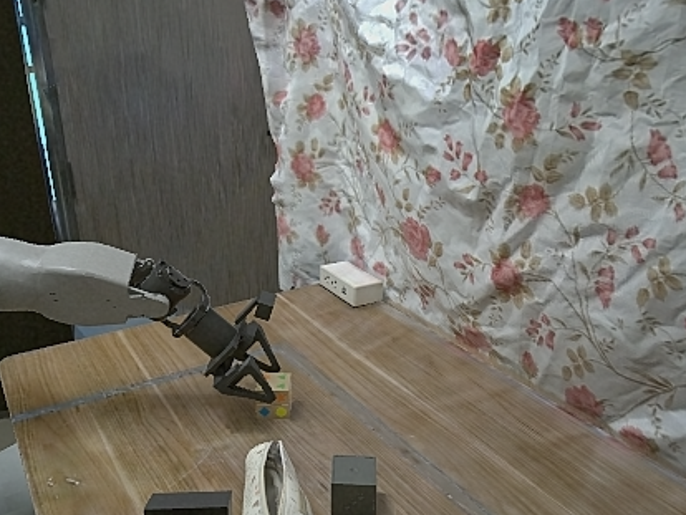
Tell me the distance from the viewpoint to the white power socket box near <350, 285>. In centimetres, please. No need to be exact. Digits only.
Answer: 131
What's the range from the camera to the pen bag near <277, 497>? In centimetres, please. No need to be exact. Digits only.
Answer: 79
Distance of the dark grey block near <358, 505> from the lens? In centimetres, please. No need to be exact. Digits only.
Answer: 75
What's the length of the vector from the dark grey block near <358, 505> to the white power socket box near <350, 285>? In centimetres, please. No need to be exact. Digits only.
Answer: 61
Range to the spot at pixel <57, 65>? In centimetres, please. No need to be exact. Digits only.
Answer: 217
Length of the straight line joining the pen bag near <277, 497> and the spot at pixel <579, 489>? In centimetres, please. No need to be exact. Digits only.
Answer: 38
Tell me the distance from the viewpoint to the spot at pixel <111, 179>. In centimetres, please. No need to be exact. Digits only.
Answer: 239
distance camera the spot at pixel <579, 489>
In centimetres, please. No need to be exact. Digits only.
Answer: 82
